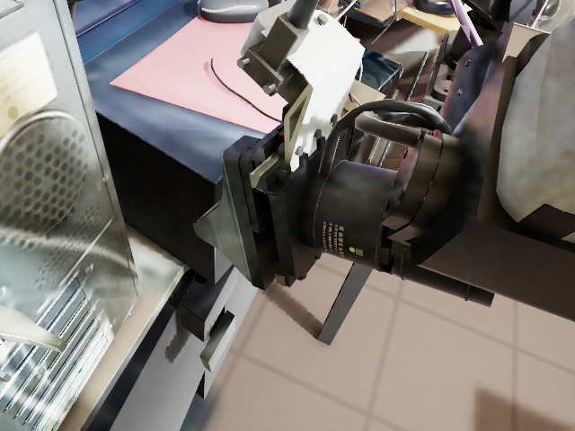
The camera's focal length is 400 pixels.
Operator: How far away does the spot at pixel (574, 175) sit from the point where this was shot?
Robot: 0.078 metres
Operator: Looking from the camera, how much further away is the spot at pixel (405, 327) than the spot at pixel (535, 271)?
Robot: 1.182 metres
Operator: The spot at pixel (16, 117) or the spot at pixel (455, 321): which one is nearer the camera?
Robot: the spot at pixel (16, 117)
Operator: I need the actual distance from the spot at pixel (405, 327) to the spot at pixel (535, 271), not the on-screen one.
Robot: 1.271 metres
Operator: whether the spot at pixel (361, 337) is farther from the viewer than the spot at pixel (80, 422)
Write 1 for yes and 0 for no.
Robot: 1
